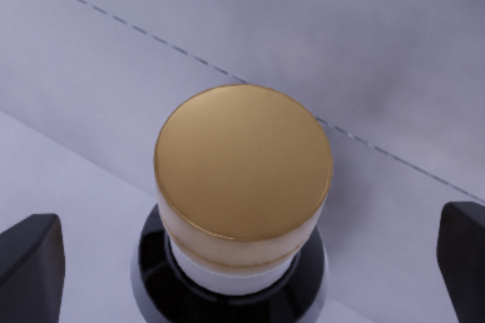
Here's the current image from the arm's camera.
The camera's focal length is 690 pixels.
Q1. distance from fingertips to the spot at (19, 73)?
A1. Roughly 263 millimetres

Q2. Say how far the tool tip is from the spot at (255, 298).
A2. Roughly 80 millimetres

